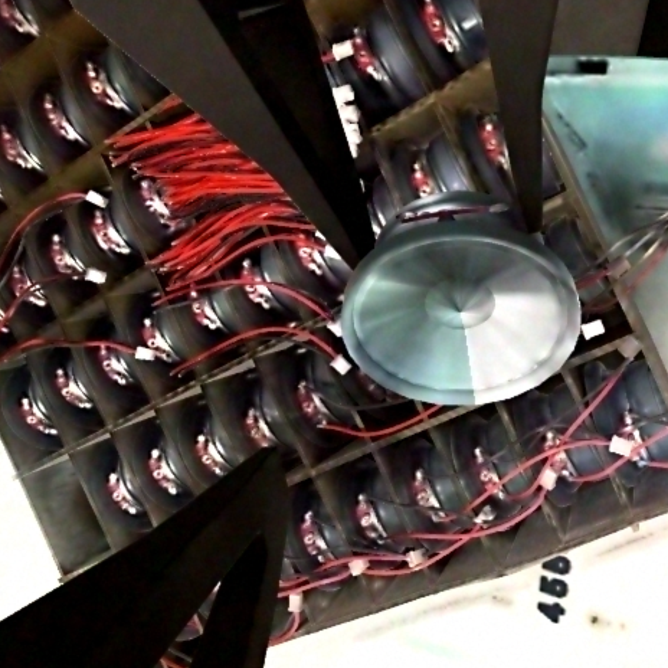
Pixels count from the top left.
Work out how far the loudspeaker @ (375, 516) is from the camera's viewpoint. In inches, please. Answer: Approx. 11.6 inches
Measure the straight-line distance from the loudspeaker @ (375, 516) to the spot at pixel (92, 180). In inches, please. Answer: Approx. 8.7 inches
Compute the norm of the vector from the spot at pixel (438, 64) to the spot at pixel (645, 415). In inches, please. Answer: Approx. 6.5 inches
How far into the scene is the spot at pixel (269, 233), counting from the camera? In inches, please. Answer: Approx. 11.5 inches
How far from the camera would you say the spot at pixel (92, 180) is? In inches, please. Answer: Approx. 14.0 inches
